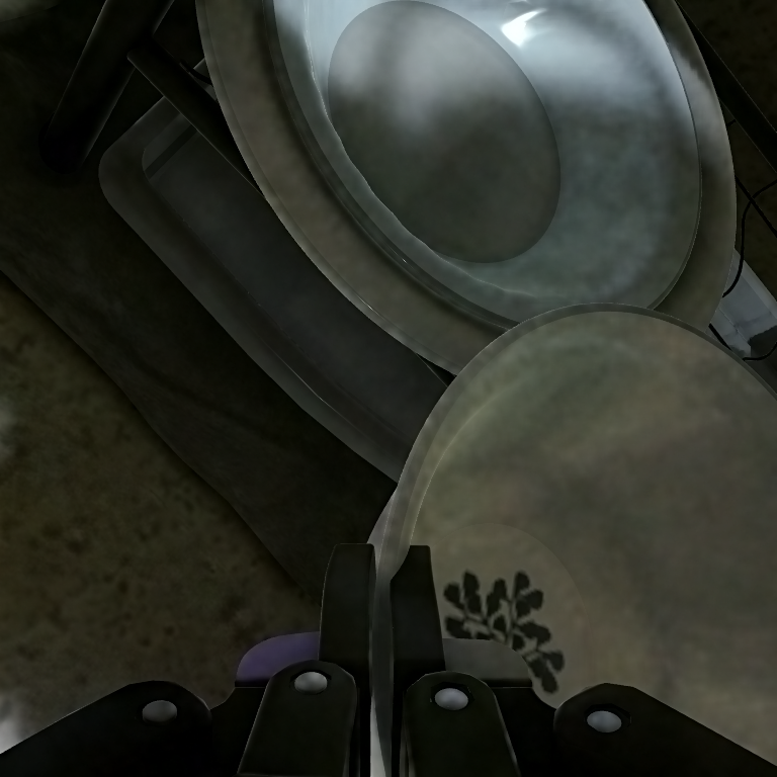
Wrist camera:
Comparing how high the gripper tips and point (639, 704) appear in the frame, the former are higher.
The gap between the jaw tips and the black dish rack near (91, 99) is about 187 millimeters.
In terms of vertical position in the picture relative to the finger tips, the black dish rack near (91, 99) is further up.
